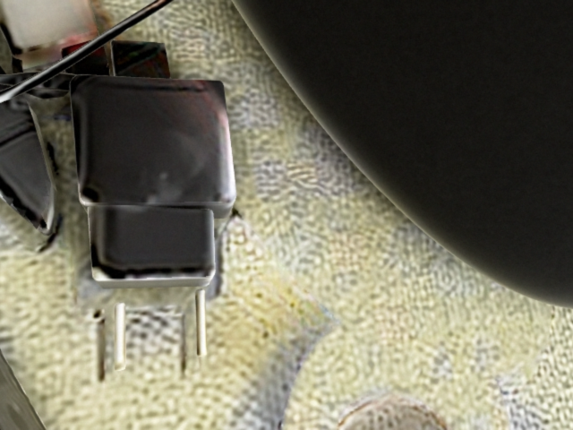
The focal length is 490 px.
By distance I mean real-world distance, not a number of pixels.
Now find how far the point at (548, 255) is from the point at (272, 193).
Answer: Somewhere around 7.7 centimeters.
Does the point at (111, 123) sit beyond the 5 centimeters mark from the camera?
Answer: Yes
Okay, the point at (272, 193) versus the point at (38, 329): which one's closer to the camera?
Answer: Going with the point at (38, 329).
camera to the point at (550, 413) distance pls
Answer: The point at (550, 413) sits about 15.6 centimeters away.
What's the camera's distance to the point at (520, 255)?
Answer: Maybe 12.5 centimeters.
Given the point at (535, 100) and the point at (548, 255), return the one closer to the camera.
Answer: Looks like the point at (535, 100).
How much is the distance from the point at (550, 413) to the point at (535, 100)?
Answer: My estimate is 10.8 centimeters.
